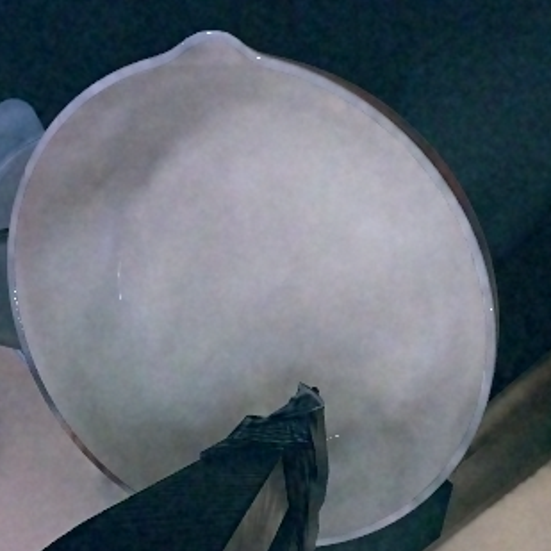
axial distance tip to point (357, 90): 40 millimetres.
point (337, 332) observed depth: 204 millimetres.
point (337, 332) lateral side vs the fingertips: Left.
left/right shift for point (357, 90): 14 millimetres left.
